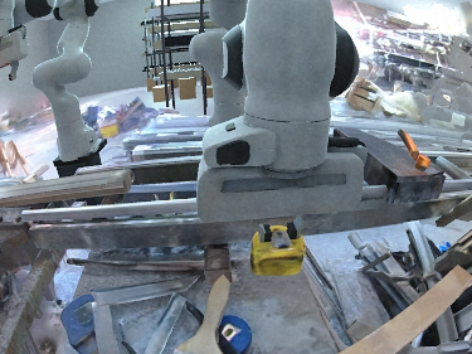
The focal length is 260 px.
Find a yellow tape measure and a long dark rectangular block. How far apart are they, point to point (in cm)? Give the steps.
Yellow tape measure: pixel (269, 263), depth ≈ 30.2 cm
Long dark rectangular block: pixel (393, 161), depth ≈ 42.9 cm
Difference in the image plane ≈ 28.5 cm
Depth difference = 42.9 - 30.2 = 12.7 cm
Straight-line distance = sqrt(difference in the image plane^2 + depth difference^2) = sqrt(28.5^2 + 12.7^2) = 31.2 cm
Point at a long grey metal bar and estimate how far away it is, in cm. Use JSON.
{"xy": [74, 232], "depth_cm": 36.8}
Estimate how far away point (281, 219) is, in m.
0.405
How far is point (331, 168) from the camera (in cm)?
27.2
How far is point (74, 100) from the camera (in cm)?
74.5
